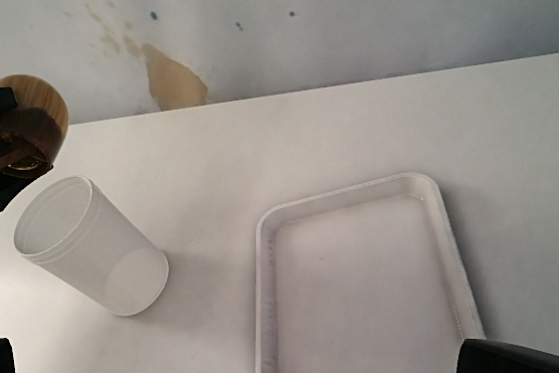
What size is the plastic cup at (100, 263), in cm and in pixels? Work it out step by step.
Real size ~ 16.6 cm
Edges: (34, 197), (145, 308)
Size in the image = sqrt((145 - 34)**2 + (308 - 197)**2) = 157 px
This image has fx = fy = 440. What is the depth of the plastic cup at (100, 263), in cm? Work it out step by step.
Distance from the camera = focal length * real size / size in the image = 440 * 16.6 / 157 = 46.5 cm
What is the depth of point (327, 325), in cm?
38.8
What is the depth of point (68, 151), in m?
0.78
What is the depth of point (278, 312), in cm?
41.6
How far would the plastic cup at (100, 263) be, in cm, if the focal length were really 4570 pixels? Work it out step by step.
Distance from the camera = focal length * real size / size in the image = 4570 * 16.6 / 157 = 483.2 cm
